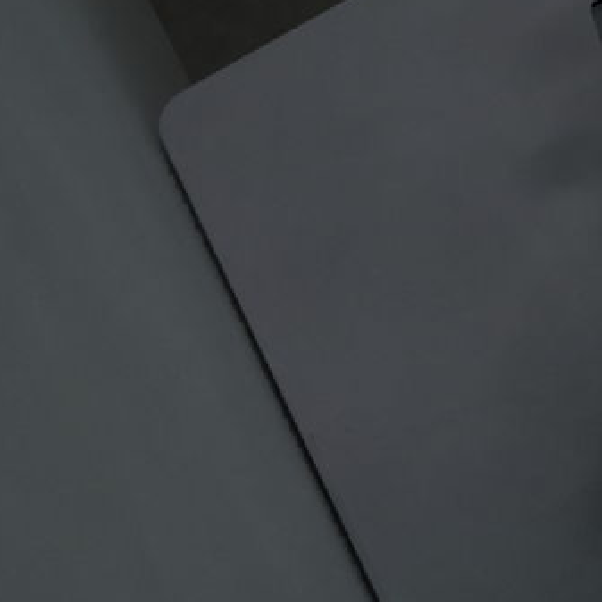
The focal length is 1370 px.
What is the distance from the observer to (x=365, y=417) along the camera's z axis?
1209 mm

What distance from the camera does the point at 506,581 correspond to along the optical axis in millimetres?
1109

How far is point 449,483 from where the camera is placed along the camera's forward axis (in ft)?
3.81

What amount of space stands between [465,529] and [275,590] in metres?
0.38

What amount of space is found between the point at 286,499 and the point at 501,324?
302 mm

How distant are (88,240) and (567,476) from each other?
50.2cm

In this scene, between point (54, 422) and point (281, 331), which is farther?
point (281, 331)

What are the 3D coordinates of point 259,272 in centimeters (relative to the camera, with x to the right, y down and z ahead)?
(-3.9, -2.7, 130.4)

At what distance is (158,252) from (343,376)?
25.8 centimetres

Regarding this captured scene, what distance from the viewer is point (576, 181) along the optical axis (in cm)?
124.6

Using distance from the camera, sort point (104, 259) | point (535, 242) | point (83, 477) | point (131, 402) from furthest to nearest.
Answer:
point (535, 242), point (104, 259), point (131, 402), point (83, 477)

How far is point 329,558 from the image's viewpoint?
1.06m

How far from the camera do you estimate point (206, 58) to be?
2.40m

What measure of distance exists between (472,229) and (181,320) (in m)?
0.37

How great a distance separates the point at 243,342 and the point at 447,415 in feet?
0.66

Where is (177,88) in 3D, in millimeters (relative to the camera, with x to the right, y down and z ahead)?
(-181, -312, 2059)

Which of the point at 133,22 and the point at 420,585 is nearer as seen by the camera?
the point at 420,585

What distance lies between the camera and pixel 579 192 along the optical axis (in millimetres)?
1240

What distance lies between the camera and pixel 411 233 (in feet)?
4.18

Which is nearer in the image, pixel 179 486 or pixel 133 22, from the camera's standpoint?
pixel 179 486

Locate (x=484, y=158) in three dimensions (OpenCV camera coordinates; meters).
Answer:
(0.172, -0.133, 1.284)

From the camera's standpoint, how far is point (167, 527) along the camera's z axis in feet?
2.08

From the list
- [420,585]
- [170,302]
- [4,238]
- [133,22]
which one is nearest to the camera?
[4,238]
